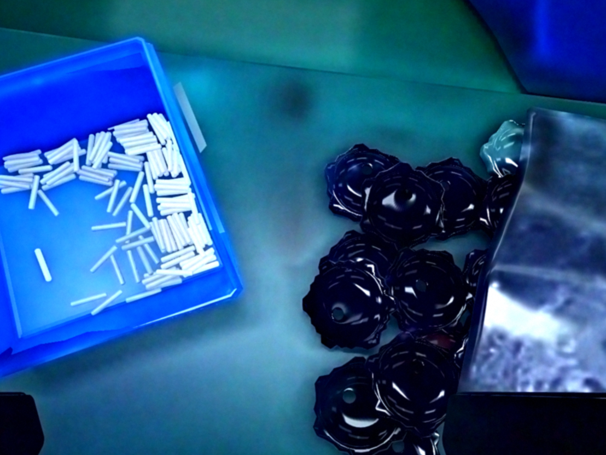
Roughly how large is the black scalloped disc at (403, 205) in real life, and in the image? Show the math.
Physical span ≈ 5.0 cm
Opposite edges: (360, 227), (442, 187)
Apparent span = √((442 − 360)² + (227 − 187)²) = 91 px
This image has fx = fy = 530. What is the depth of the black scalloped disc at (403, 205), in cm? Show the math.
Depth = focal length × physical span ÷ apparent span = 530 × 5.0 ÷ 91 = 29.1 cm
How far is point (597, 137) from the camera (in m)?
0.29
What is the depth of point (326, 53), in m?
0.36
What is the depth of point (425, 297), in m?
0.26
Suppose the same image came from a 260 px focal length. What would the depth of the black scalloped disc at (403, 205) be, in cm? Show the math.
Depth = focal length × physical span ÷ apparent span = 260 × 5.0 ÷ 91 = 14.3 cm
